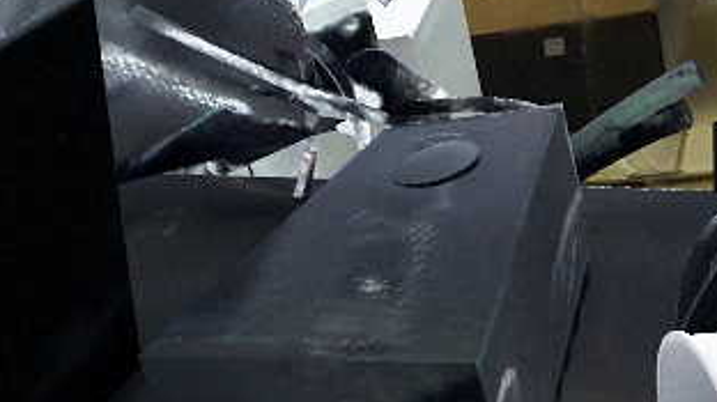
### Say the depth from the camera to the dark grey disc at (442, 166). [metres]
The photo places the dark grey disc at (442, 166) at a depth of 0.558 metres.

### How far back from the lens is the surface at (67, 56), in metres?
From the viewpoint of this photo, the surface at (67, 56) is 0.527 metres away.

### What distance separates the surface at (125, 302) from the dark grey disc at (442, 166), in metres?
The dark grey disc at (442, 166) lies at a distance from the surface at (125, 302) of about 0.162 metres.

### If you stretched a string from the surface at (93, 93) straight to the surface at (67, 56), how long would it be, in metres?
The real-world distance between the surface at (93, 93) and the surface at (67, 56) is approximately 0.025 metres.

